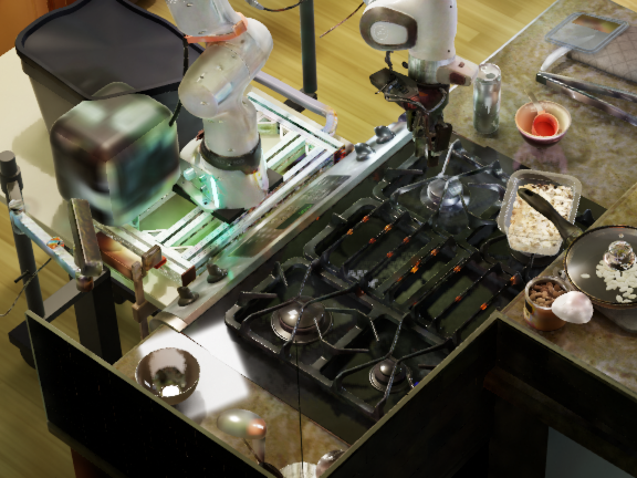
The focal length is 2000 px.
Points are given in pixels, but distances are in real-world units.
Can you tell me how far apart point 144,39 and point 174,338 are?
75.4 cm

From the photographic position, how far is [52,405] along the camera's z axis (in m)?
3.661

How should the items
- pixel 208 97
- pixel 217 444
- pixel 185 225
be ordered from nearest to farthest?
pixel 217 444 → pixel 208 97 → pixel 185 225

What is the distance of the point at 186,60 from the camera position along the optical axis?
3992mm

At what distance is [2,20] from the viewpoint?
5.476 meters

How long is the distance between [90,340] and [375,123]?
1320 mm

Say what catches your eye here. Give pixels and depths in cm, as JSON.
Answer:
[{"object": "clear plastic lid", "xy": [570, 33], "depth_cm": 439.6}, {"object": "shiny metal utensil", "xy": [551, 81], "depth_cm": 429.7}, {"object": "black stove grate", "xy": [447, 271], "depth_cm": 390.6}, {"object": "round pan", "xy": [622, 259], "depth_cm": 360.4}]

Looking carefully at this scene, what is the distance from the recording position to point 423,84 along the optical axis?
3753 mm

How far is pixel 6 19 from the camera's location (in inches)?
215.93

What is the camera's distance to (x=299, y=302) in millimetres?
3829

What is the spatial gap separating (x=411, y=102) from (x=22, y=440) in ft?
5.584

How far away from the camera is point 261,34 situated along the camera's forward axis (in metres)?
3.982

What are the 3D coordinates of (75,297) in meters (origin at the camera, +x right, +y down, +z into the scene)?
(-0.495, 0.118, 4.076)

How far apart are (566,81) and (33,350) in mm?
1380

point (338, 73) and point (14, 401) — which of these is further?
point (338, 73)

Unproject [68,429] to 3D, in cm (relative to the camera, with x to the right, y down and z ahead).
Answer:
(-46.1, 35.1, 367.7)

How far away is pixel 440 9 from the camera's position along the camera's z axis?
12.048 ft

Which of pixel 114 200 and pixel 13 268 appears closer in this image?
pixel 114 200
